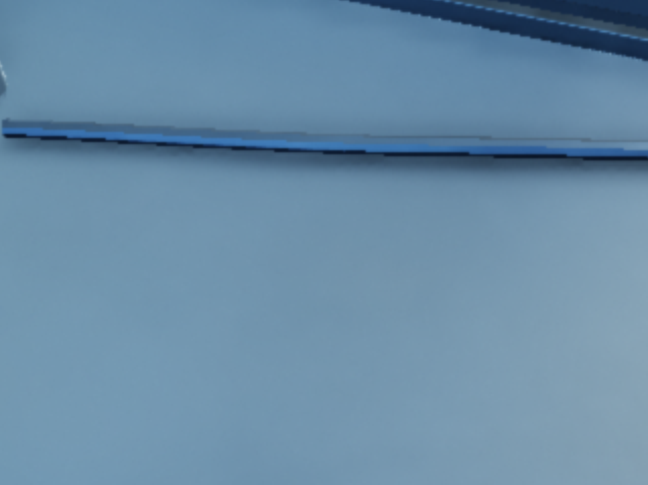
### Give the depth of the thin blue-grey bar at (29, 128) relative to the camera. I need it in millimetres.
433 mm.

### Estimate the distance between the camera and the point at (486, 149). I need it in millimetres.
399 mm.

### Tell me the distance between the point at (3, 177) and the thin blue-grey bar at (29, 128). I need it in millimetres.
19 mm.

### Depth estimate for the point at (567, 366), please. I need it in millimetres.
348 mm.

### The point at (413, 167) and the point at (370, 477): which of them is farther from the lens?
The point at (413, 167).

### Tell me if the point at (421, 238) is beyond 700 mm from the camera.
Nope.

